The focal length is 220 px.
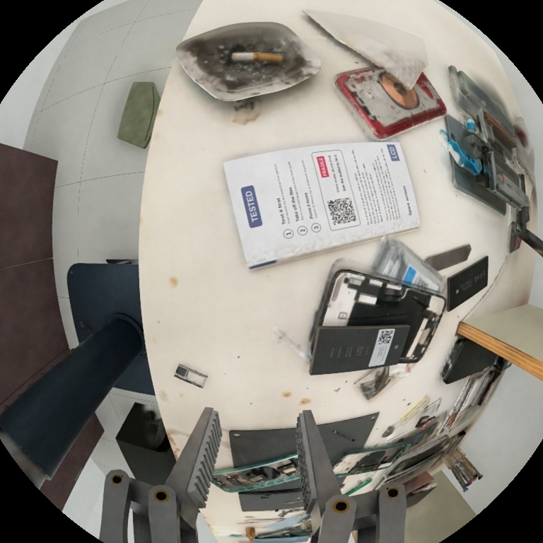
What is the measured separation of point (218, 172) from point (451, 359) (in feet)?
1.17

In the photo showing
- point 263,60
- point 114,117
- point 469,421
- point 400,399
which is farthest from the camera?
point 114,117

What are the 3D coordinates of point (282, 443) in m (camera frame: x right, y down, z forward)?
(0.013, 0.207, 0.208)

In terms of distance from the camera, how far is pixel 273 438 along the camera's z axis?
204 mm

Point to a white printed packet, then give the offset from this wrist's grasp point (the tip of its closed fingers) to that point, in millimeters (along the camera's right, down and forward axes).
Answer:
(266,208), offset (4, -134, 55)

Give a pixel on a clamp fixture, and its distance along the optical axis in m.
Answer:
(480, 150), 0.148 m

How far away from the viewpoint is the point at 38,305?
650mm

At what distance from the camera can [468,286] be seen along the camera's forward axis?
0.20m

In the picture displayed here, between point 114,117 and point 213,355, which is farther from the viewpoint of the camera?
point 114,117

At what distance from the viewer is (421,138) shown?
0.542 ft

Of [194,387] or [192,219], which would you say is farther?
[194,387]

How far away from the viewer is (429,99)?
0.507 ft

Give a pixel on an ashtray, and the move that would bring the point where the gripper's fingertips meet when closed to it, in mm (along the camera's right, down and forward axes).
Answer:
[212,56], offset (-45, -280, 20)

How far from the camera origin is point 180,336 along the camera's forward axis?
0.17 meters

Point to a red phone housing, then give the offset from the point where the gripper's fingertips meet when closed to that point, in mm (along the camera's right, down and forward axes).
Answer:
(377,101), offset (111, -254, 48)

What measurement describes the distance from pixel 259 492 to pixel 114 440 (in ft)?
5.56

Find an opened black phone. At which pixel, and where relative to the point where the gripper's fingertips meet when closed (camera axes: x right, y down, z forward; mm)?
(366, 297), offset (88, -66, 70)

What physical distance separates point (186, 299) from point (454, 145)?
0.984 ft

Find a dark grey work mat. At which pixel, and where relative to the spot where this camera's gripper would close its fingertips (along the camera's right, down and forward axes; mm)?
(283,445), offset (23, 123, 105)

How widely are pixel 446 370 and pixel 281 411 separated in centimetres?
23.6

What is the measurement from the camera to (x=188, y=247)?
0.16 m

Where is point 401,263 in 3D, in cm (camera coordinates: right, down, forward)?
(12.0, -0.7, 17.7)

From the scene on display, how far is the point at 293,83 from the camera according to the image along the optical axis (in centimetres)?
12.6
